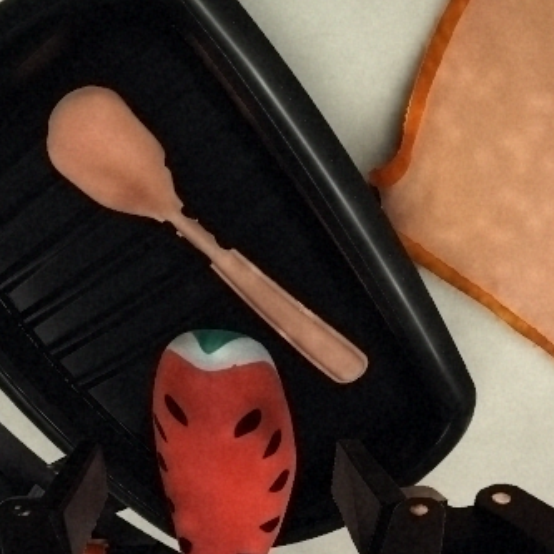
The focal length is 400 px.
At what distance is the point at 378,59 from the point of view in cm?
12.9

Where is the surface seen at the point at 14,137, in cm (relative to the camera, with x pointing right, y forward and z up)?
(-9.6, 11.9, 4.8)

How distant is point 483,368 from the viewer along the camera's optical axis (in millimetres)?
187

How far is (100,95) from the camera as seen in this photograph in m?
0.114

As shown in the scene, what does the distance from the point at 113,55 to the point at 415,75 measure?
11.1cm

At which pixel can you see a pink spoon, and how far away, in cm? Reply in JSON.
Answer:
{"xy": [93, 152], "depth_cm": 11.6}

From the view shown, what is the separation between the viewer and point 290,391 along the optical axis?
17.0cm

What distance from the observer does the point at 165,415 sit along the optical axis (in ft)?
0.422

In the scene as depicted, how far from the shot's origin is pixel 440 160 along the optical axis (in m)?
0.140

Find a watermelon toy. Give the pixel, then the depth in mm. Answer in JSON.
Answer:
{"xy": [210, 441], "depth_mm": 124}

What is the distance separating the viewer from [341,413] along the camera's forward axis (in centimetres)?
17.8

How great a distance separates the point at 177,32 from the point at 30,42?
50 mm

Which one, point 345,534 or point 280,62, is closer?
point 280,62

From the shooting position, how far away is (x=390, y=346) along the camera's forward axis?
167 mm

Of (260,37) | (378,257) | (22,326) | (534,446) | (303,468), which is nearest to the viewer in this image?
(260,37)

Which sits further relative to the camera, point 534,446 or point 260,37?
point 534,446

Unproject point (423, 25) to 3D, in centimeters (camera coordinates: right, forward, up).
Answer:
(6.0, 12.6, 9.1)

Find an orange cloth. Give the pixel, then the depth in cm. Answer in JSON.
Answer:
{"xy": [501, 150], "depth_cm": 14.5}

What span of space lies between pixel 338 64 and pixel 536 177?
0.104 m

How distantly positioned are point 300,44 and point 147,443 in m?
0.182
